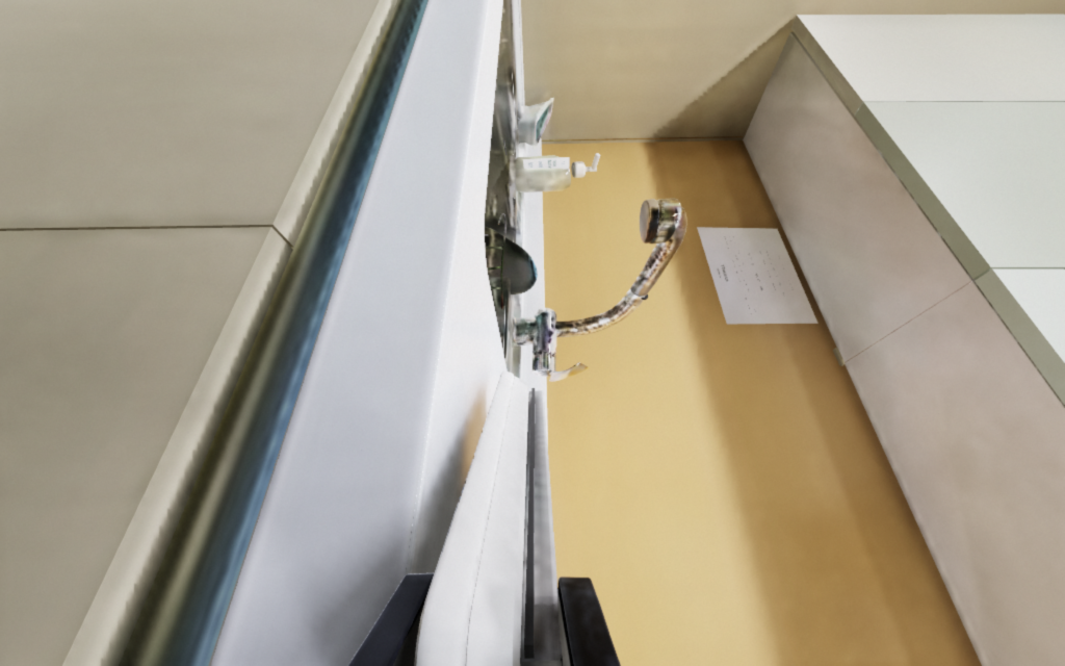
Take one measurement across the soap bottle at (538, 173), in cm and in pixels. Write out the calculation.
True size ≈ 12.5 cm
Edges: (515, 175), (569, 172)
Size in pixels = sqrt((569 - 515)^2 + (175 - 172)^2) = 54 px
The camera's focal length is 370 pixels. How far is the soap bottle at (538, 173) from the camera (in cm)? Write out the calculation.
Depth = focal length * true size / size in pixels = 370 * 12.5 / 54 = 85.6 cm
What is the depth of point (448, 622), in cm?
6.1
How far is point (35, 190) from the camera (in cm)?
19.8
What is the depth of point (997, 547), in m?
0.53
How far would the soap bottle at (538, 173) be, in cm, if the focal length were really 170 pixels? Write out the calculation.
Depth = focal length * true size / size in pixels = 170 * 12.5 / 54 = 39.4 cm
